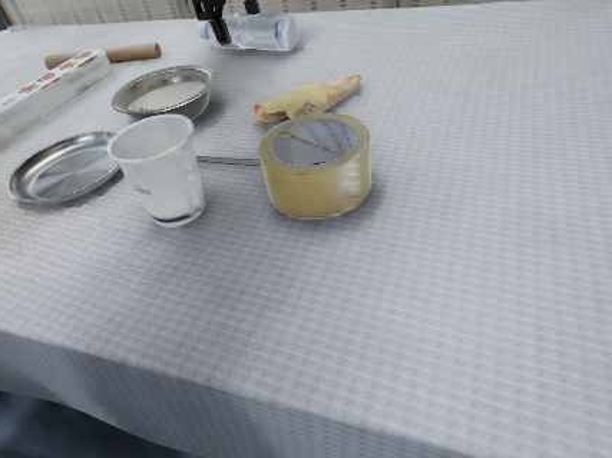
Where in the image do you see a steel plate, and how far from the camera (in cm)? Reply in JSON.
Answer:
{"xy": [50, 171], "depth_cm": 50.6}

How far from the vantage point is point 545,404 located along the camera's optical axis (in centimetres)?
24.0

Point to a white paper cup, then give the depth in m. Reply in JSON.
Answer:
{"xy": [166, 192], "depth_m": 0.367}

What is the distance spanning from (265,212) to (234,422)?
0.591 ft

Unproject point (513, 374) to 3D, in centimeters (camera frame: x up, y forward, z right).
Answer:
(-8.6, 25.5, 12.2)

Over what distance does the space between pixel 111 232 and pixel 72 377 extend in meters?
0.13

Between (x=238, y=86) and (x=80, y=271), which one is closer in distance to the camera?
(x=80, y=271)

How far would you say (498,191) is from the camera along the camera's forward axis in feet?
1.22

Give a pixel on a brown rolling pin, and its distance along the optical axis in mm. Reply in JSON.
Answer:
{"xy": [119, 55], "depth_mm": 741}

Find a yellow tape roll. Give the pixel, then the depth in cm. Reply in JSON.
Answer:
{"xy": [334, 189], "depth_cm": 35.7}

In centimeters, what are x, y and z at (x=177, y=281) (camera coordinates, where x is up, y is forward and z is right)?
(-4.3, 34.6, -10.6)

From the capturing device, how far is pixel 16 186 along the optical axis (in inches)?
18.83

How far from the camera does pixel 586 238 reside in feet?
1.06

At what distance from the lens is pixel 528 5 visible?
2.218ft

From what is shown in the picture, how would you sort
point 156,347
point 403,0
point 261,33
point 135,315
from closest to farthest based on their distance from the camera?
point 156,347, point 135,315, point 261,33, point 403,0

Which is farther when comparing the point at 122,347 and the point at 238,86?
the point at 238,86

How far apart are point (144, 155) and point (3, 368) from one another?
25.7 cm

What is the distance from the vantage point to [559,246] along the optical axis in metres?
0.32

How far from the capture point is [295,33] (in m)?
0.67

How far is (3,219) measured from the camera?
44.6 centimetres

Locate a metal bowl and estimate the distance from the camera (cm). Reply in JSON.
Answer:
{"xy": [132, 90], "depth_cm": 57.3}

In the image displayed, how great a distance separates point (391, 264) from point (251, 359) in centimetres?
12.8
